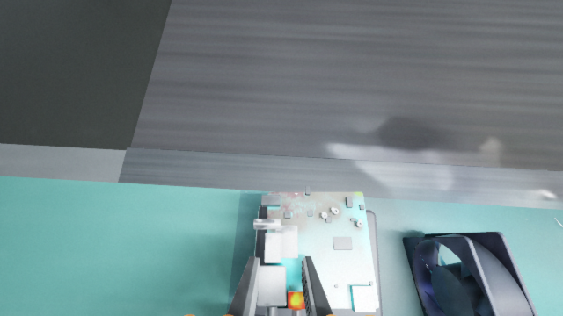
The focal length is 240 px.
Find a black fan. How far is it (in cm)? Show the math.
Position in the image: (446, 292)
Edges: (411, 273), (520, 273)
Apparent size = 520 − 411 = 109 px
Real size ≈ 13.4 cm
Depth = focal length × real size / apparent size = 240 × 13.4 / 109 = 29.5 cm
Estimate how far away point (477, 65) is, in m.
0.464
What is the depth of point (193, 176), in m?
0.386
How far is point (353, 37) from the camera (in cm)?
48.7
